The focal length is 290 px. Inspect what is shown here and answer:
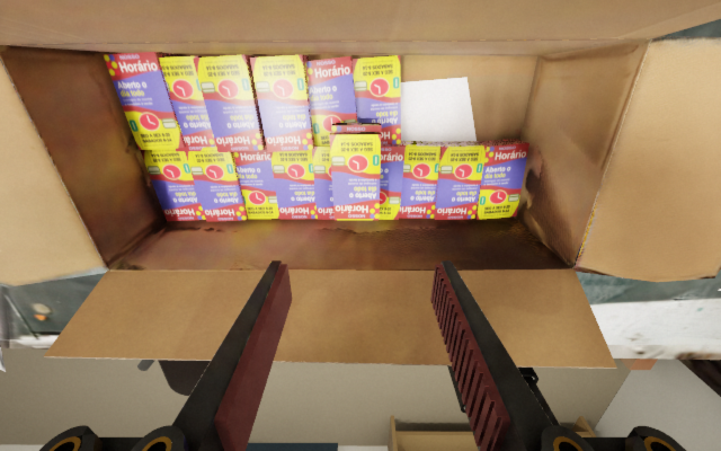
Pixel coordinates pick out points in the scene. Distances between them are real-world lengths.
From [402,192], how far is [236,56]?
0.728 ft

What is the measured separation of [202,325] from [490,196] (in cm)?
33.1

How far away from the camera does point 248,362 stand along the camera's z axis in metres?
0.088

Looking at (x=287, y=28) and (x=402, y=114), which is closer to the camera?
(x=287, y=28)

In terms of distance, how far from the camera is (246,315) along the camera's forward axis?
4.08 inches

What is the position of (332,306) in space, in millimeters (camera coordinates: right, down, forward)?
(-24, 71, 257)

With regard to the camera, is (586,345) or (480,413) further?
(586,345)

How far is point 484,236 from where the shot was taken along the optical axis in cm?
33.6

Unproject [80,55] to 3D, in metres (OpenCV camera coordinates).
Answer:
(-0.248, -0.150, 0.259)

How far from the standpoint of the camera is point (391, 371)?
1.840m

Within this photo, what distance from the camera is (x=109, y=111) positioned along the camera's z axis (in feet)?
0.944

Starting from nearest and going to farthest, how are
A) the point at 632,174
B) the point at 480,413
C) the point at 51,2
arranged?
the point at 480,413 < the point at 51,2 < the point at 632,174

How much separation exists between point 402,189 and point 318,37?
0.198m

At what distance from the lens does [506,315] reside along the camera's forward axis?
252mm

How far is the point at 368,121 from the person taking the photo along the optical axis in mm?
329

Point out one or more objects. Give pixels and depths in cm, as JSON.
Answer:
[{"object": "white paper", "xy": [432, 117], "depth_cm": 34.4}]

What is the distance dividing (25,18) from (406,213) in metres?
0.328

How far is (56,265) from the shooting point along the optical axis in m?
0.261
